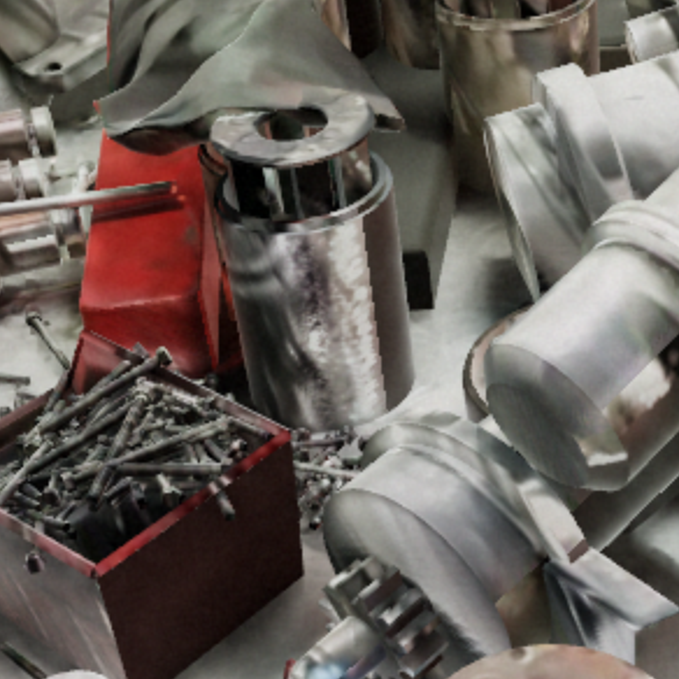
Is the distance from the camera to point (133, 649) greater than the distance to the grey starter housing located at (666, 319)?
yep
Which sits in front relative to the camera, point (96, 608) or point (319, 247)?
point (96, 608)
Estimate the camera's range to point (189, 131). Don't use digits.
seven hundred four millimetres
